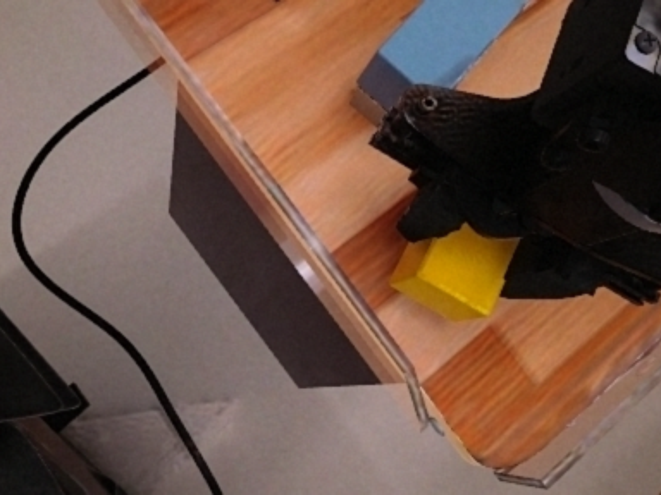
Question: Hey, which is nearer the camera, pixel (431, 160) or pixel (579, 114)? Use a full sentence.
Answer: Between pixel (431, 160) and pixel (579, 114), the one more in the foreground is pixel (579, 114).

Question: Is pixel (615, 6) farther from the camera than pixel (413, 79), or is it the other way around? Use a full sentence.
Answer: Of pixel (615, 6) and pixel (413, 79), the more remote from the camera is pixel (413, 79).

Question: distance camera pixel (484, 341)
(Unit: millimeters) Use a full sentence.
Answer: Along the camera's viewing axis, pixel (484, 341) is 299 millimeters out.

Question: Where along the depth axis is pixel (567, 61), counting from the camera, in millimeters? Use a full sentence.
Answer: Seen from the camera, pixel (567, 61) lies at a depth of 149 millimeters.

